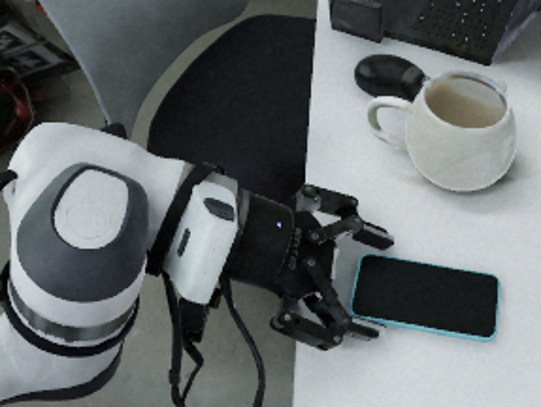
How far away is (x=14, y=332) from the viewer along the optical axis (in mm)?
345

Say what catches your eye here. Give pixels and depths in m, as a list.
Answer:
- cream mug [475,112]: 0.557 m
- teal phone [449,300]: 0.468 m

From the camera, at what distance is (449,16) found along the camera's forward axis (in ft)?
2.264

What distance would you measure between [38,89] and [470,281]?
1890 mm

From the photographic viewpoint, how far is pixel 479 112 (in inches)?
21.78

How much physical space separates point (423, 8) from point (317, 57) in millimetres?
176

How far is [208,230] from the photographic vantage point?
35.1 centimetres

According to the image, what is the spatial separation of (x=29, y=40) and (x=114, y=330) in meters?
1.482

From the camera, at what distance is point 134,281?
0.328 metres

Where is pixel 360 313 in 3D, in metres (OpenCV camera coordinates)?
(0.084, 0.103, 0.478)

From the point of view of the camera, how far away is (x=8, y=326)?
0.357m

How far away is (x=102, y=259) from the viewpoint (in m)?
0.307

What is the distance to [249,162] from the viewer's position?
2.982 ft

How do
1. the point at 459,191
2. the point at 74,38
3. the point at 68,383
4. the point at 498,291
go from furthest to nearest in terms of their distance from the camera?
the point at 74,38 → the point at 459,191 → the point at 498,291 → the point at 68,383

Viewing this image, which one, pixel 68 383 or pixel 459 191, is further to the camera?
pixel 459 191

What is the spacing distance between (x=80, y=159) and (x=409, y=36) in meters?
0.486

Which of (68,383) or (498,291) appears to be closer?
(68,383)

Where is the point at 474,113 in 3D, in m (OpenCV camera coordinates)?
(0.227, -0.105, 0.560)
